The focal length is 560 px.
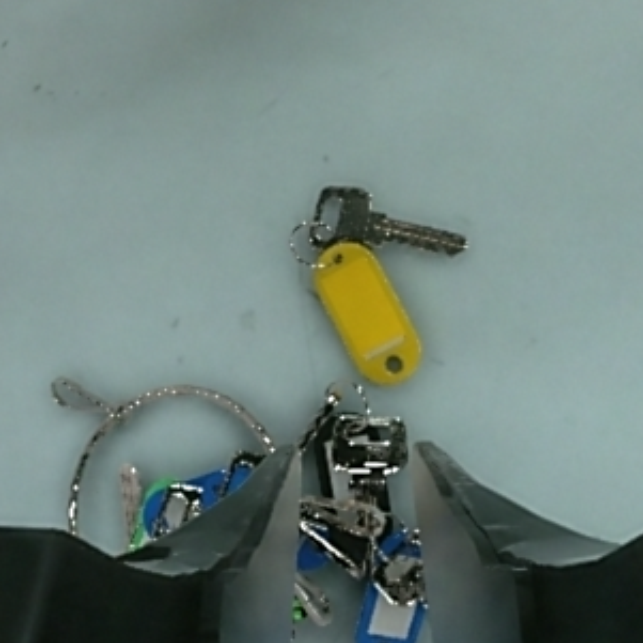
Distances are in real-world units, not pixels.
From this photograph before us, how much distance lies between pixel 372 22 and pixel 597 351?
0.143 meters

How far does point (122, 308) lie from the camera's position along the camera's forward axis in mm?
200

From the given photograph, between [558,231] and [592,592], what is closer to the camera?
[592,592]

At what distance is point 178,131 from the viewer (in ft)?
0.663

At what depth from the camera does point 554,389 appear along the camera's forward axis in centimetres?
16.6

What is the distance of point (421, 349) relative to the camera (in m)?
0.176

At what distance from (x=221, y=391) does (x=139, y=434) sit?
36 millimetres

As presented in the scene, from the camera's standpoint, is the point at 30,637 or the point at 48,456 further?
the point at 48,456

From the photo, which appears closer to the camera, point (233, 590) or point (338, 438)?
point (233, 590)

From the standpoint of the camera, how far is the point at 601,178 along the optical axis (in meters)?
0.169

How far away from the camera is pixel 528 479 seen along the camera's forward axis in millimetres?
165

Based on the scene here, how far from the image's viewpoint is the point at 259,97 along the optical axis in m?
0.197

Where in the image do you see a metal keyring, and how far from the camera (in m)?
[131,404], 0.189 m

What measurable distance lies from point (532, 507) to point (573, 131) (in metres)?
0.129

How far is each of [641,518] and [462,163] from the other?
133 millimetres

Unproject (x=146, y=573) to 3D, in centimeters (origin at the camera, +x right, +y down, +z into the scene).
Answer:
(-1.5, 2.1, 4.2)

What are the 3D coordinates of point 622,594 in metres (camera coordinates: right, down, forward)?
(0.022, 0.019, 0.033)

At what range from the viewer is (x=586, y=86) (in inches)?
6.81
